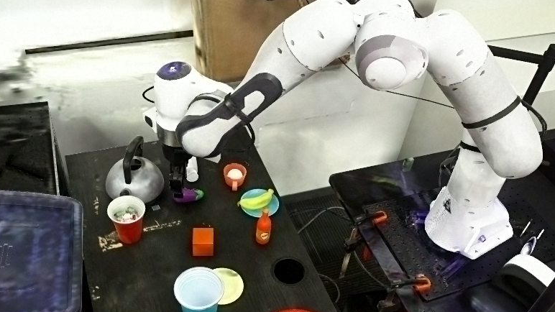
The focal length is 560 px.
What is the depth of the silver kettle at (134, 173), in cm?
133.4
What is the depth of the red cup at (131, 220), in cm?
131.5
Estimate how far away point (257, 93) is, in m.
1.018
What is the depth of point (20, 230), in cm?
115.8
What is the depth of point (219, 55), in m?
1.728
